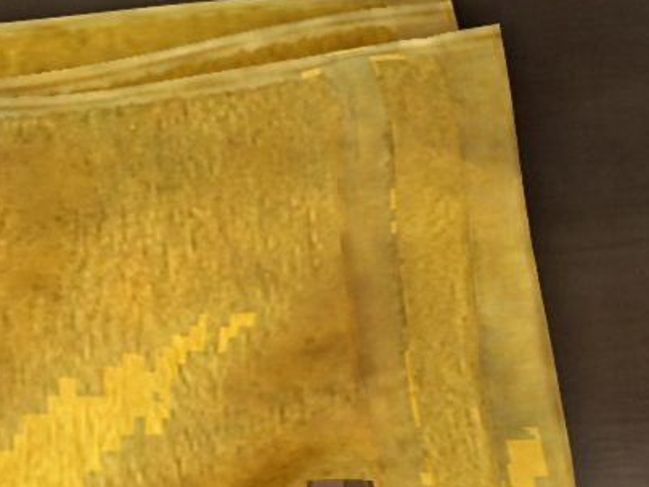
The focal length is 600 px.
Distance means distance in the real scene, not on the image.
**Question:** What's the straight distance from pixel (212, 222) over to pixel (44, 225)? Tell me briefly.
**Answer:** About 43 mm, straight-line.

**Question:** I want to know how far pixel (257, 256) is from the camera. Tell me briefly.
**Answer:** I'd estimate 144 mm.

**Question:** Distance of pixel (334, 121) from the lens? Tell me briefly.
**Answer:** 145 mm or so.

